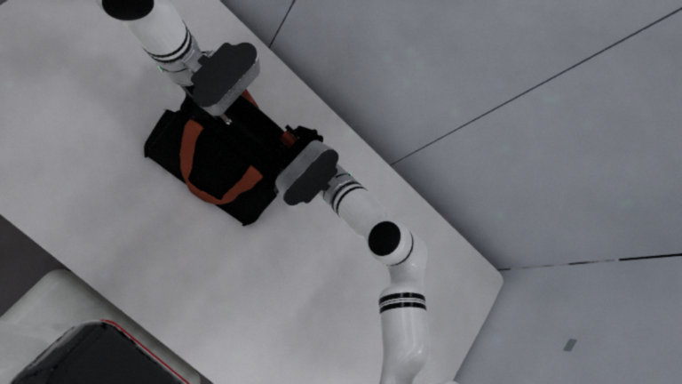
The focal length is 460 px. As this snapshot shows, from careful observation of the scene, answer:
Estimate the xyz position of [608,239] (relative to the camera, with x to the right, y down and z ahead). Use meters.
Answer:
(0.518, 0.092, 0.890)

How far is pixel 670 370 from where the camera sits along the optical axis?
687 mm

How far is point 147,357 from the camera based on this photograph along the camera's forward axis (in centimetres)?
32.3

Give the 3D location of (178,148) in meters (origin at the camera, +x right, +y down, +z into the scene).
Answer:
(-0.293, -0.077, 0.828)

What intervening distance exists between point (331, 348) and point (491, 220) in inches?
18.62

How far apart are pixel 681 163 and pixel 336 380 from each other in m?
0.719

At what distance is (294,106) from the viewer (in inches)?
40.63

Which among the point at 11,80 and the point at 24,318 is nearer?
the point at 11,80

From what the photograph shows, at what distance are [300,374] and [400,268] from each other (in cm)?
43.3

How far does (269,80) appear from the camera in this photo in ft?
3.350

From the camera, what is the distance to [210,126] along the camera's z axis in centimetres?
79.2

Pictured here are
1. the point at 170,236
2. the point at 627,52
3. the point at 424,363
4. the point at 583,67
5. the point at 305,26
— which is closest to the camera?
the point at 424,363

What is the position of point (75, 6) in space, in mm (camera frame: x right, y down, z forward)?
(-515, -358, 891)

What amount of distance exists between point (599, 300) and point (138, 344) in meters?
0.851

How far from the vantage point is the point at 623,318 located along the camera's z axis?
0.811 m

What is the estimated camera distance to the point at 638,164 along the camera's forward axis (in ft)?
2.406

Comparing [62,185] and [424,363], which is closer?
[424,363]

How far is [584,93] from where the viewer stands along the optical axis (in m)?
0.701

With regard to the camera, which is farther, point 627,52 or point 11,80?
point 11,80

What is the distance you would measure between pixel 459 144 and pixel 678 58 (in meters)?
0.424

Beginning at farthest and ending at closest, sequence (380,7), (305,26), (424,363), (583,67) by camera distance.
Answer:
(305,26) > (380,7) > (583,67) > (424,363)

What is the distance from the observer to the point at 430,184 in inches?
44.75

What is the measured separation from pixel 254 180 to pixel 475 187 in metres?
0.507
